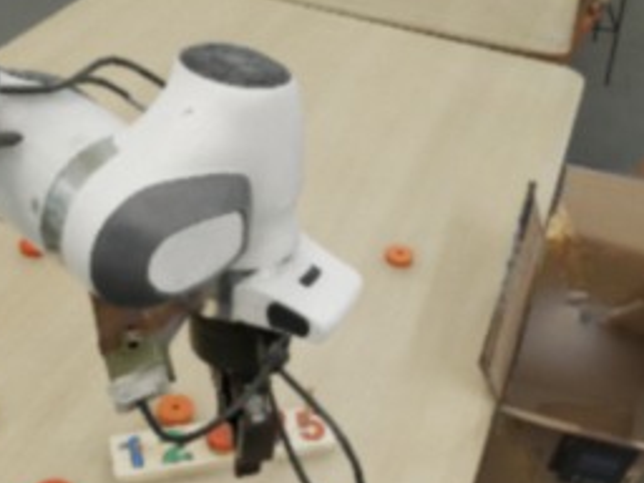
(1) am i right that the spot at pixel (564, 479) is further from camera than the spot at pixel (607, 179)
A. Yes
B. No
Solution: B. No
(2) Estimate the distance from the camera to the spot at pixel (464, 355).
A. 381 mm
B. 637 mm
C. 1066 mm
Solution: C. 1066 mm
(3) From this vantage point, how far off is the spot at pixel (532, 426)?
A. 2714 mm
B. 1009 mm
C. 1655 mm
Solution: B. 1009 mm
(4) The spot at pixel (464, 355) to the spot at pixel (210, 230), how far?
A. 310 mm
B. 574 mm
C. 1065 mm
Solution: B. 574 mm
